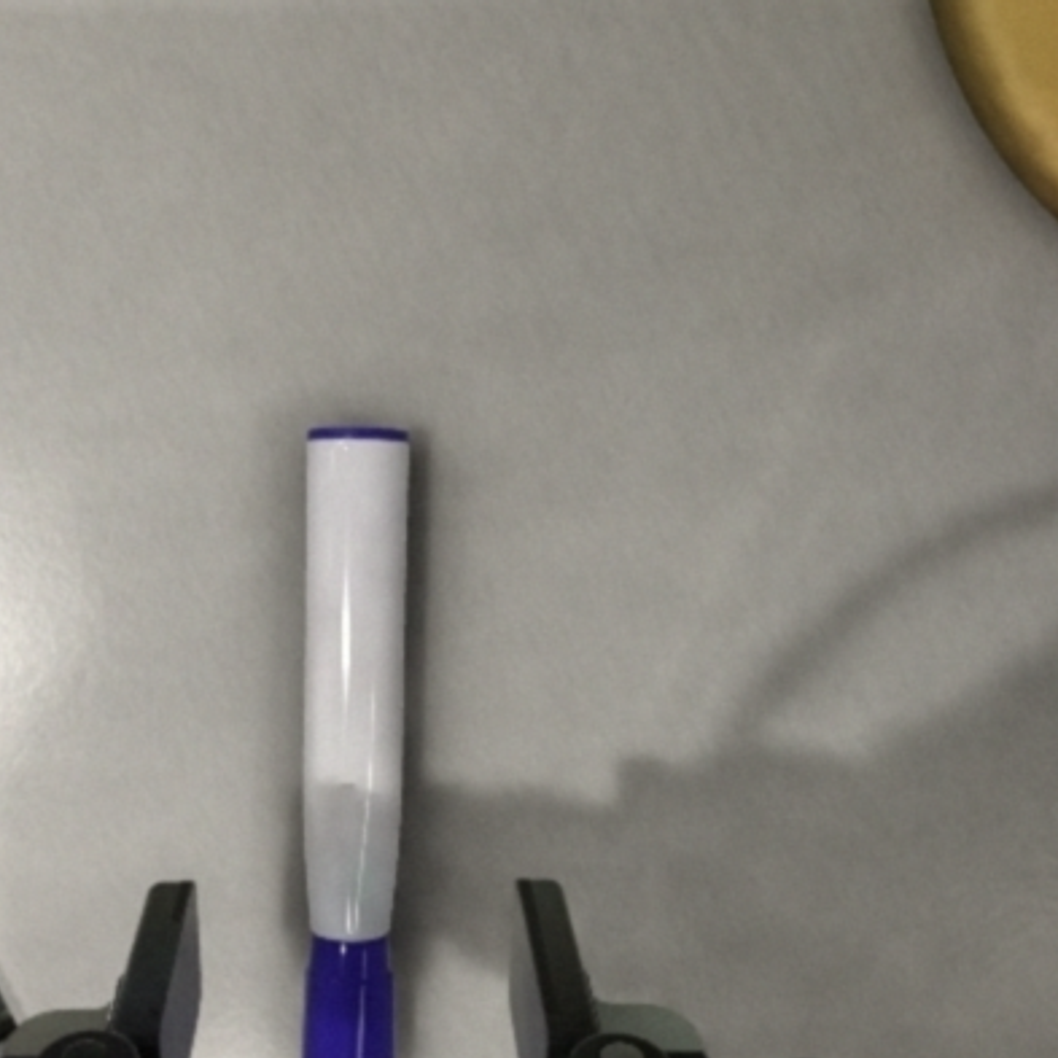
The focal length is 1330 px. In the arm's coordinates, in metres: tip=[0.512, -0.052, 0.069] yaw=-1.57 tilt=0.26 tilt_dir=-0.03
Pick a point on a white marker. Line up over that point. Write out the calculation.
White marker: at (364, 467)
Where the gripper would land: (355, 852)
Gap right in the image ≈ 0.002 m
Gap up in the image ≈ 0.071 m
Image right, in the arm's axes = (cos(yaw), sin(yaw)) = (cos(-1.57), sin(-1.57)) = (0.001, -1.000)
Image up, in the arm's axes = (-sin(yaw), cos(yaw)) = (1.000, 0.001)
Move = gap right * image right + gap up * image up = 0.002 * (0.001, -1.000) + 0.071 * (1.000, 0.001) = (0.071, -0.002) m
Target = tip + move = (0.512, -0.052) + (0.071, -0.002) = (0.583, -0.054) m
Distance to move = sqrt(0.071^2 + (-0.002)^2) = 0.071 m
Already lined up (within 0.02 m)? 0.071 >= 0.02, so no
